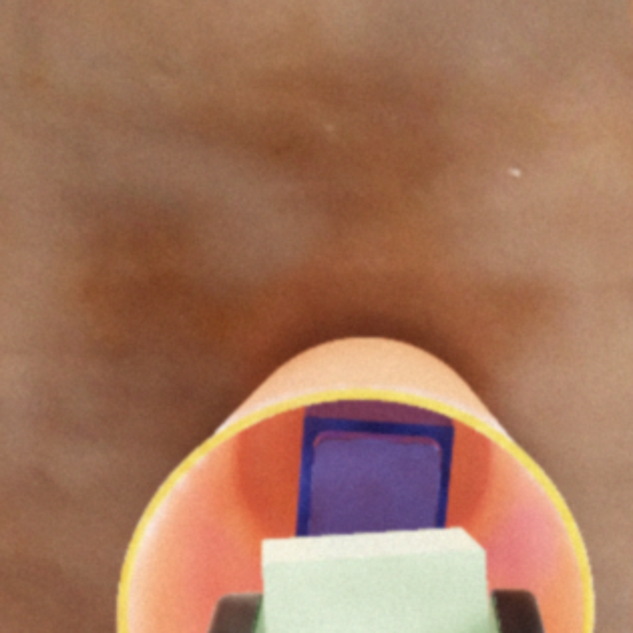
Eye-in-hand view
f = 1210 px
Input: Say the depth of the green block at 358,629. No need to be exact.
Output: The depth is 7 inches.
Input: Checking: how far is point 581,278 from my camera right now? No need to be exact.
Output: I'd estimate 10 inches.
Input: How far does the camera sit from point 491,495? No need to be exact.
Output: Around 11 inches.
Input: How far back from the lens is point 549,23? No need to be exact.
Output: It's roughly 10 inches from the lens.
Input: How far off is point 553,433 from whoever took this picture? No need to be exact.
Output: Estimated at 11 inches.
